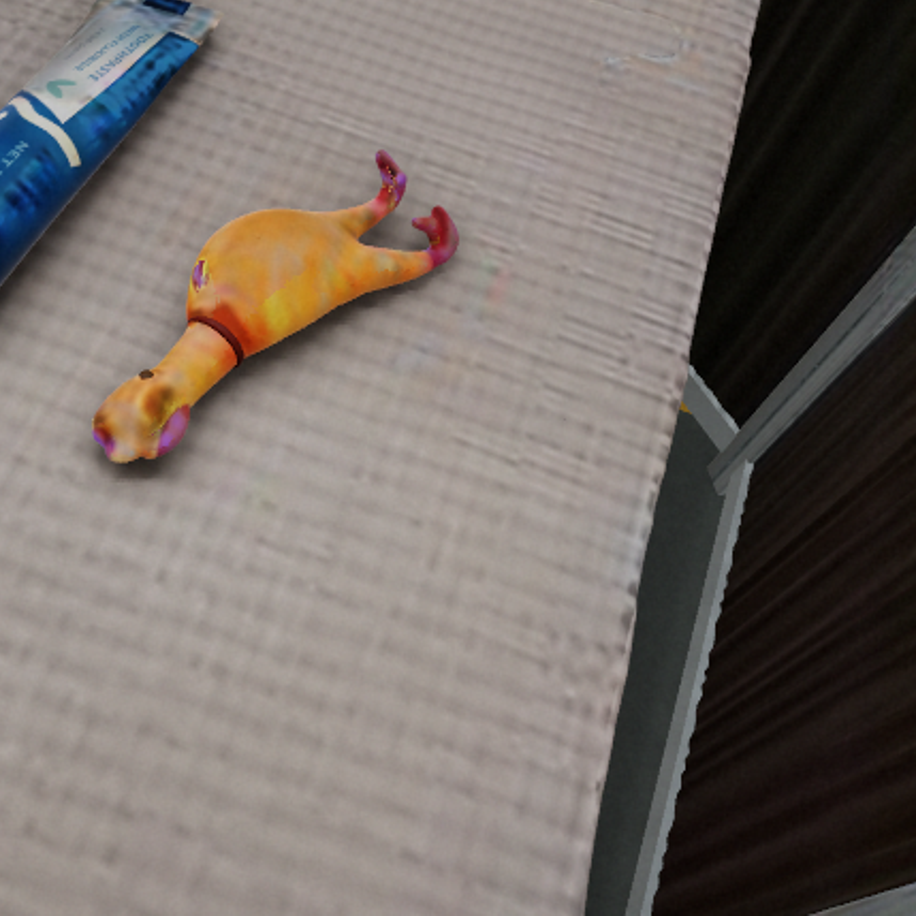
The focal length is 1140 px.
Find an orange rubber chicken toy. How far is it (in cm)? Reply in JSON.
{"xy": [302, 270], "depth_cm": 37.6}
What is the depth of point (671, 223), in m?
0.464
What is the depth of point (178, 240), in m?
0.411
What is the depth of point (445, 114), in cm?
47.0
